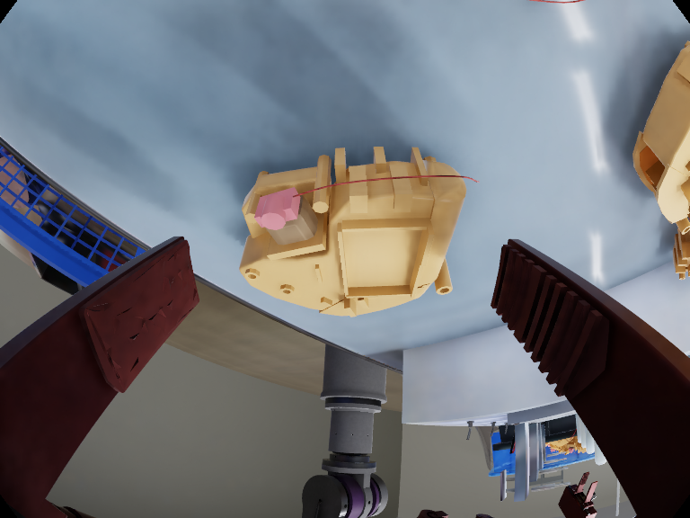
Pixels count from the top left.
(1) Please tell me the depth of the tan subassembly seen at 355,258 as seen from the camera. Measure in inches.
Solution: 3.9
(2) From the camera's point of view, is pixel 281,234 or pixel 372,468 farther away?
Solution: pixel 372,468
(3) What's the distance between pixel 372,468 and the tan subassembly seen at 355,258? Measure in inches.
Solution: 24.3
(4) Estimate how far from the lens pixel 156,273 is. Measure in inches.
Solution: 2.4
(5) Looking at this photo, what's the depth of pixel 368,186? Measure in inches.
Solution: 3.1
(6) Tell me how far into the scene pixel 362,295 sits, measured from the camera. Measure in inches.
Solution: 4.4
